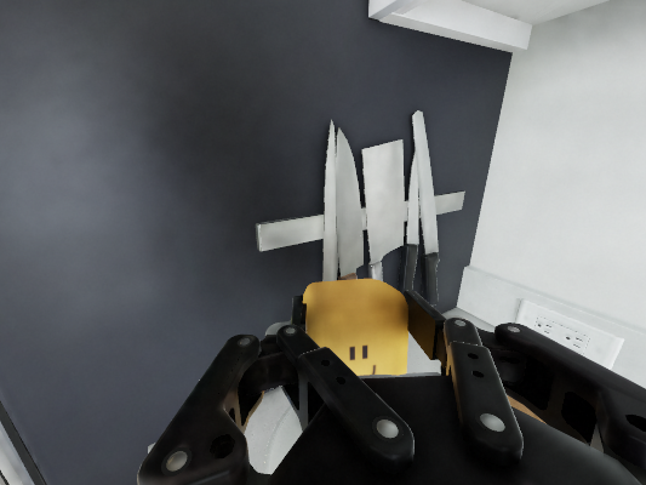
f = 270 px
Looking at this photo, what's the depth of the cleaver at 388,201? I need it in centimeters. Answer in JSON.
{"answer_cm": 40.9}
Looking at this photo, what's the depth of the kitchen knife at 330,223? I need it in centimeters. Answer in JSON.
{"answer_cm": 36.2}
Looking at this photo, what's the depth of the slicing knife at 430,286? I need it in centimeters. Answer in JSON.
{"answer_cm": 52.6}
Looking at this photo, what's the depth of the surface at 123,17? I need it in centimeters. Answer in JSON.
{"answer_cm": 20.7}
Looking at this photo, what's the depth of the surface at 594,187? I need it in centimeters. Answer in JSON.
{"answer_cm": 43.7}
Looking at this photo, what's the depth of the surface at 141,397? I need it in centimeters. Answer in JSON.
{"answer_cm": 30.4}
